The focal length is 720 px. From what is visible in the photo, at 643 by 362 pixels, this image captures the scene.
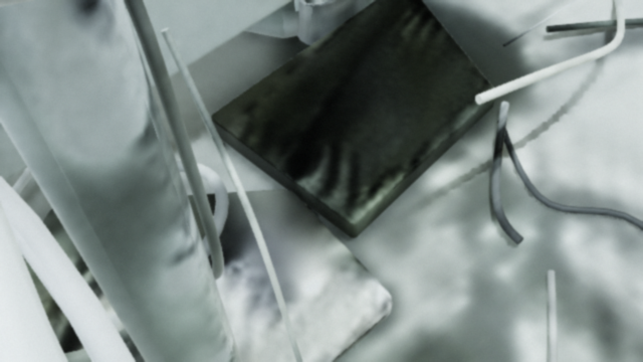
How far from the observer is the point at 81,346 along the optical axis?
0.42m

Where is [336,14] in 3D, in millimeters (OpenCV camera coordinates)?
(11, -125, 545)

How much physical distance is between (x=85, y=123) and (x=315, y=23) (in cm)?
35.9

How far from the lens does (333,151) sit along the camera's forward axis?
482mm

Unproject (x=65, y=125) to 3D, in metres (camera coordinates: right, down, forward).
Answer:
(-0.071, -0.015, 0.201)

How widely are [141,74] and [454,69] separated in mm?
349

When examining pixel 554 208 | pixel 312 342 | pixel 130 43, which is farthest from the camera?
pixel 554 208

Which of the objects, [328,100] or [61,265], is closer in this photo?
[61,265]

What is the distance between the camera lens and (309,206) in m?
0.48

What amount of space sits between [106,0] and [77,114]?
1.33 inches

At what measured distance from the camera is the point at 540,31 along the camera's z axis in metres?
0.57

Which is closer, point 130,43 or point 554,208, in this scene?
point 130,43

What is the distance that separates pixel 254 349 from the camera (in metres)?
0.42

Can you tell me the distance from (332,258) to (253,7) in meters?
0.16

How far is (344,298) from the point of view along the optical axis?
433mm

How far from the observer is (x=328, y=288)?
1.435 feet

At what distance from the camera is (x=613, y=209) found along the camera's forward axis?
0.47 m
